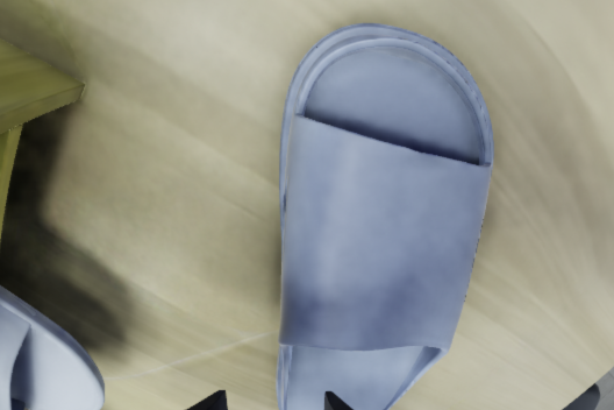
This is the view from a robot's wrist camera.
Point [358, 395]: still ahead of the fingertips after they advance 35 millimetres in the direction they face? Return a boolean. -> True
whats the distance to point [373, 73] from the gripper fingers
Tell me briefly. -> The Euclidean distance from the gripper fingertips to point [373, 73] is 145 millimetres.
Lateral offset direction of point [187, 304] relative to the TCP: left or right? Tell me briefly. -> Relative to my fingers, point [187, 304] is on my left.
Based on this wrist cam shot, is point [358, 395] left of where the TCP is now? Return a boolean. -> False
Please tell me the depth of point [187, 304] as seen from the camera. Tell me briefly. -> The z-distance from the camera to point [187, 304] is 225 millimetres.
Tell me whether the hand should shift up or down, as the wrist camera sees it, to point at point [187, 304]. Tell me briefly. -> To be aimed dead at point [187, 304], I should move in my camera view up.
